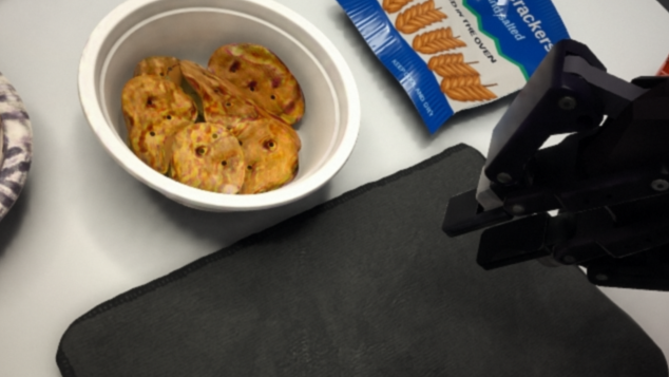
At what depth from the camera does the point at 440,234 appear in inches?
16.98

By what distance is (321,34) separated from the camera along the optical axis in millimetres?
410

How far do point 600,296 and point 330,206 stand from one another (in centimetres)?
18.3

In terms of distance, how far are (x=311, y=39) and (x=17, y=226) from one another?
19.9 cm

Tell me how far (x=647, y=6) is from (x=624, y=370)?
1.367 feet

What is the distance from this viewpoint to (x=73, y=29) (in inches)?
17.03

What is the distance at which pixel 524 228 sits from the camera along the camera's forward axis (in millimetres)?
305

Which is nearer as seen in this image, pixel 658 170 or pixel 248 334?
pixel 658 170

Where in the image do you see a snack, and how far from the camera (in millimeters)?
[244, 109], 391 millimeters

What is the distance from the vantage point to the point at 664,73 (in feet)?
1.750

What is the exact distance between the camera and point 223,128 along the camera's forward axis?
373 millimetres

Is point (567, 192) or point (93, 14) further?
point (93, 14)

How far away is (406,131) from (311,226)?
0.115 meters

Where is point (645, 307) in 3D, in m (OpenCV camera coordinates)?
(0.217, 0.083, 0.453)

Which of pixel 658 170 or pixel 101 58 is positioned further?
pixel 101 58

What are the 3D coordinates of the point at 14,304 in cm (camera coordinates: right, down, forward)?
(-16.1, 5.8, 33.5)

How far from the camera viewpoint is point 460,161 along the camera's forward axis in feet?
1.525

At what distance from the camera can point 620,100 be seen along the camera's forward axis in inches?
8.82
